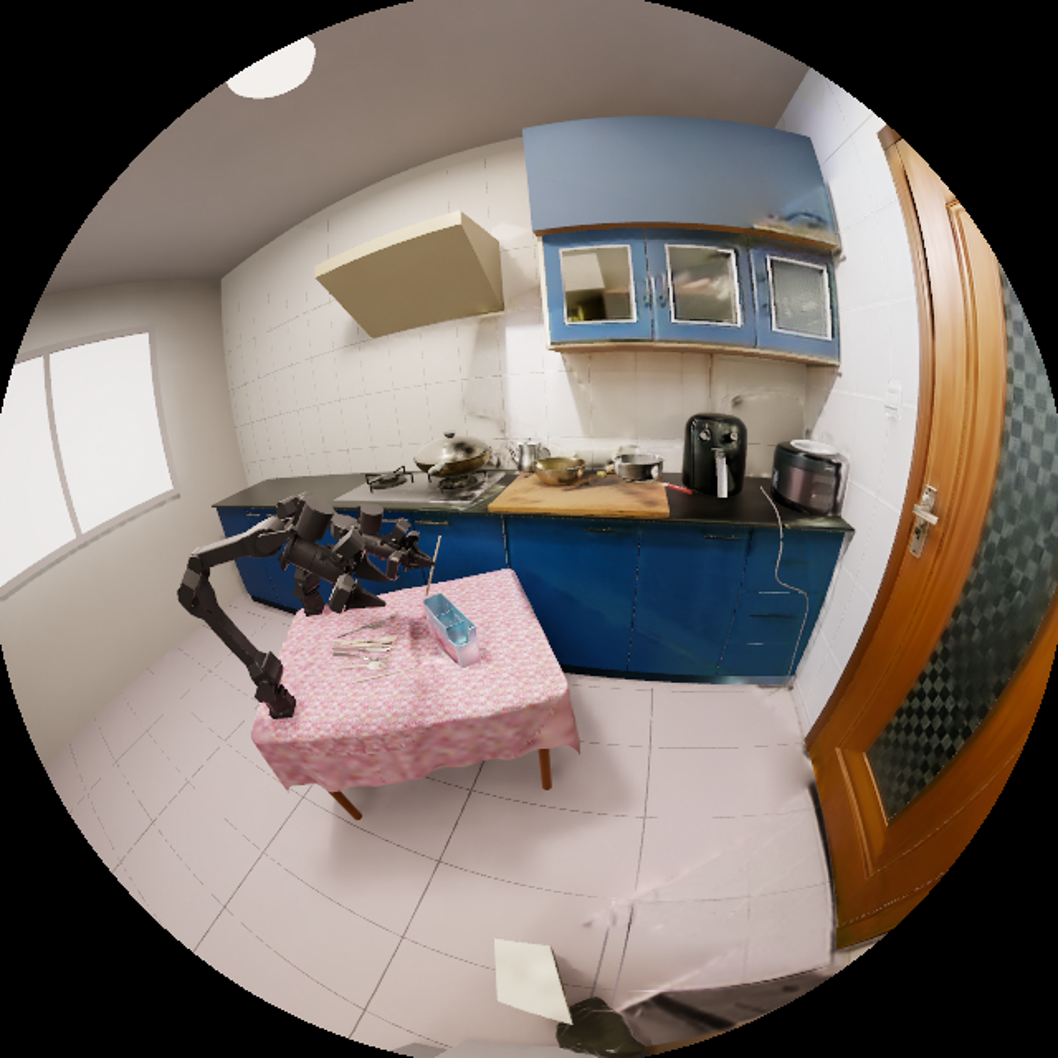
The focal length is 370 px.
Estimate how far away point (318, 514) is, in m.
0.57
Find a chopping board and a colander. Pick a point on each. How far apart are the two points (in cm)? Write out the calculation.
Chopping board: at (647, 500), depth: about 123.3 cm
Colander: at (551, 476), depth: about 139.3 cm
Gap across the image: about 33.6 cm
Depth gap = 139.3 - 123.3 = 16.0 cm
Straight-line distance = sqrt(gap across the image^2 + depth gap^2) = sqrt(33.6^2 + 16.0^2) = 37.2 cm
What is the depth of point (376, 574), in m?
0.71
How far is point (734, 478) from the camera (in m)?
1.20
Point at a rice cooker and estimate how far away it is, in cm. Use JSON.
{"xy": [802, 473], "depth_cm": 102.9}
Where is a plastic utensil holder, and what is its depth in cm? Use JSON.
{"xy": [460, 653], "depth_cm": 86.1}
